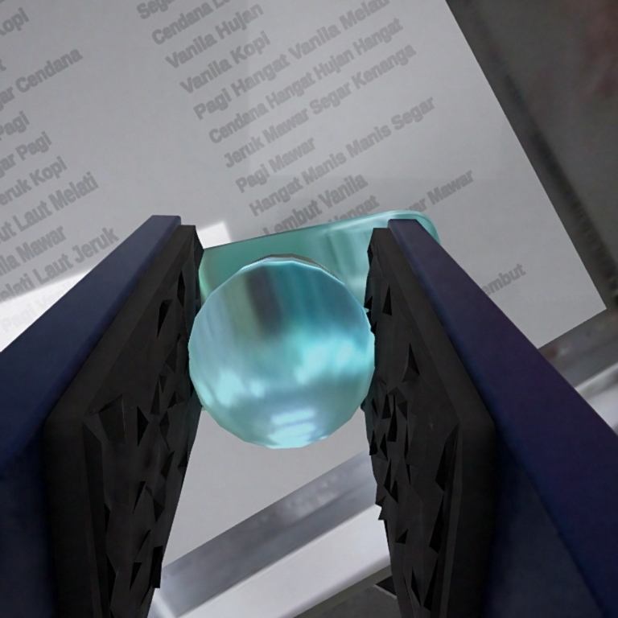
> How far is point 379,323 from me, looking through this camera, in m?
0.076
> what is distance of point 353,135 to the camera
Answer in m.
0.210
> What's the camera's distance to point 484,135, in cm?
21.1
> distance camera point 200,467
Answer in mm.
221
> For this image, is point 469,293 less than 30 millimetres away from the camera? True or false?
False.
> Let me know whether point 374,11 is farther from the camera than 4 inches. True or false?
True.
